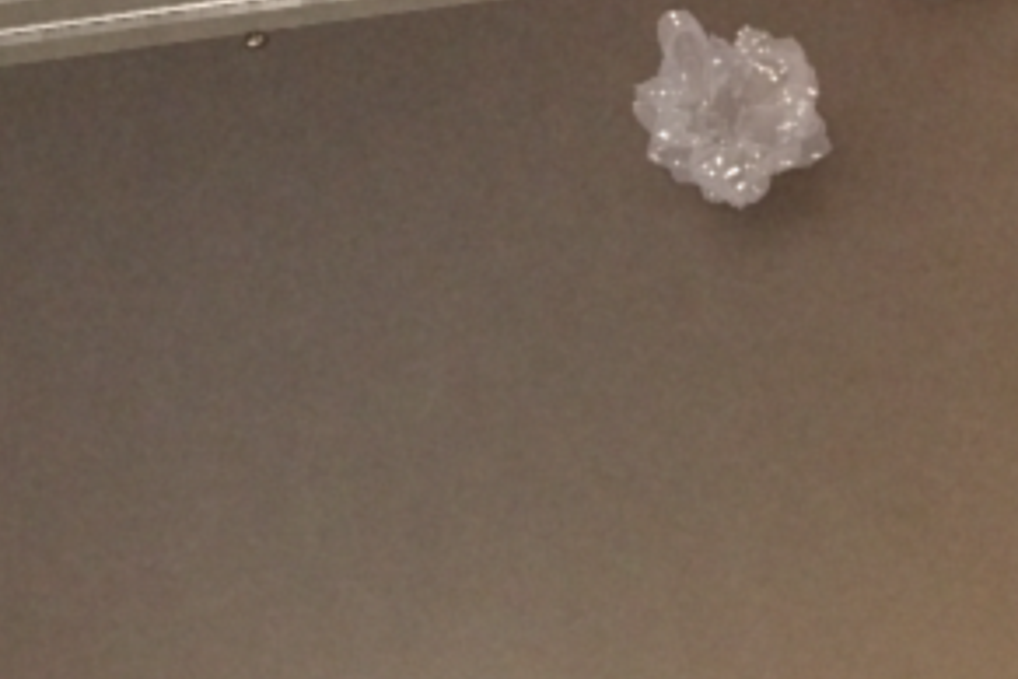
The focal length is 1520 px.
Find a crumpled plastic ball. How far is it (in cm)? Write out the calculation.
Location: (729, 117)
Edge pixels: (633, 84), (828, 144)
Apparent size = sqrt((828 - 633)^2 + (144 - 84)^2) = 204 px
Real size: about 6.7 cm
Distance from the camera = focal length * real size / apparent size = 1520 * 6.7 / 204 = 49.9 cm
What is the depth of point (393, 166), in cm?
54.4
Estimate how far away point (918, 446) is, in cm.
43.8
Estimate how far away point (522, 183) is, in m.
0.529
